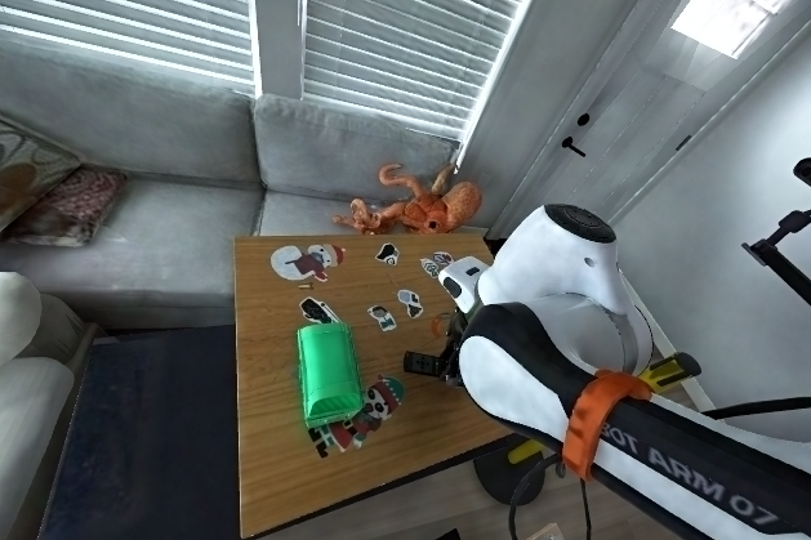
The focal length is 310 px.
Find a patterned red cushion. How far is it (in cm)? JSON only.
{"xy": [83, 206], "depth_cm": 103.8}
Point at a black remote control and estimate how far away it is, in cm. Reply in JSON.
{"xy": [410, 358], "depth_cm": 53.0}
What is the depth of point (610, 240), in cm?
27.3
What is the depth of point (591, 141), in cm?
187.5
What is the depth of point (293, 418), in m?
0.469
